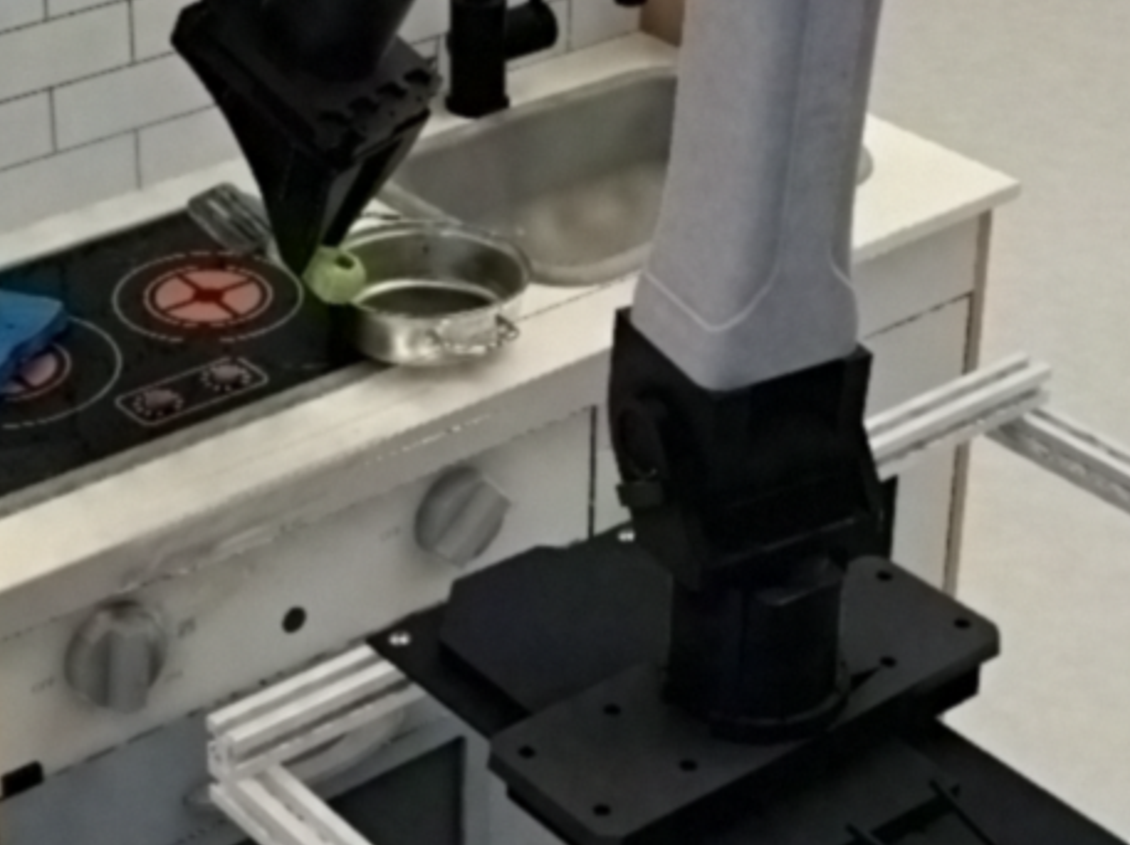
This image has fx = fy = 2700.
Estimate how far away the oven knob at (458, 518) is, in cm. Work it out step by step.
True size ≈ 4.6 cm
Opposite edges: (424, 553), (494, 483)
Size in pixels = sqrt((494 - 424)^2 + (553 - 483)^2) = 99 px
Distance from the camera = focal length * true size / size in pixels = 2700 * 4.6 / 99 = 125.5 cm
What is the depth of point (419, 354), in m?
1.234
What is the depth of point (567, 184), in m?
1.527
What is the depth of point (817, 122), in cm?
87.1
